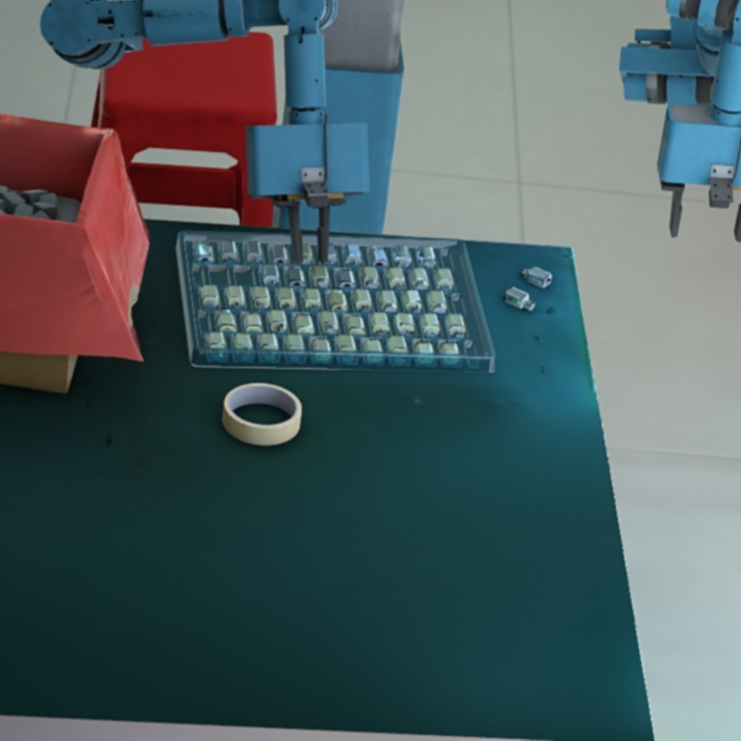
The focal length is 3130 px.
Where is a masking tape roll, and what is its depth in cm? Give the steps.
Pixel: (271, 431)
Edges: (222, 409), (300, 418)
Size in the image = √((300 − 222)² + (418 − 409)²) = 79 px
Actual size ≈ 8.8 cm
Depth = focal length × actual size ÷ size in the image = 3130 × 8.8 ÷ 79 = 348.7 cm
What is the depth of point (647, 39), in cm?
393.3
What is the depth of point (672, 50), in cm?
388.7
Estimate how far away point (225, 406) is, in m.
3.535
